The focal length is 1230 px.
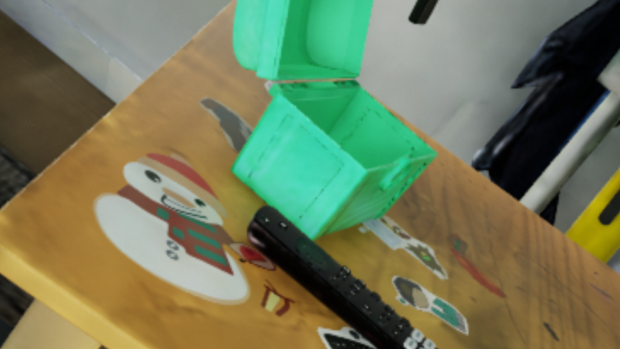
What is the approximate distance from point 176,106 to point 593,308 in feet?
1.333

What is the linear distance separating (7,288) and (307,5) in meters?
1.504

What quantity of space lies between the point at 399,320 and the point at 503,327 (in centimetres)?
16.3

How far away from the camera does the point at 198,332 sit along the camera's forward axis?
58.6 cm

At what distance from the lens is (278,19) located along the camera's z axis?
742mm

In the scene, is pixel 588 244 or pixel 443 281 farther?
pixel 588 244

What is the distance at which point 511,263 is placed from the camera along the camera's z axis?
3.180ft

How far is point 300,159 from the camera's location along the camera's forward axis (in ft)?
2.450

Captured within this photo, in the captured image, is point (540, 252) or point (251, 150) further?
point (540, 252)

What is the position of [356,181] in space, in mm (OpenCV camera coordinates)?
(28, 4, 731)

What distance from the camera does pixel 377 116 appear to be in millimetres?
865

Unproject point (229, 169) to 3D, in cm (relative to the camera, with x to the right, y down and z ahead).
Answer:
(-5.1, -0.3, 77.1)

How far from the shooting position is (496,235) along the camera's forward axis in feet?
3.290

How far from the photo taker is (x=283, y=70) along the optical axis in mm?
780

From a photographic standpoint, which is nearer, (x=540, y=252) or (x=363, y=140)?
(x=363, y=140)

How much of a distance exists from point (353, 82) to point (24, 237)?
36.0 centimetres

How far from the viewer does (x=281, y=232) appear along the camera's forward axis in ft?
2.280
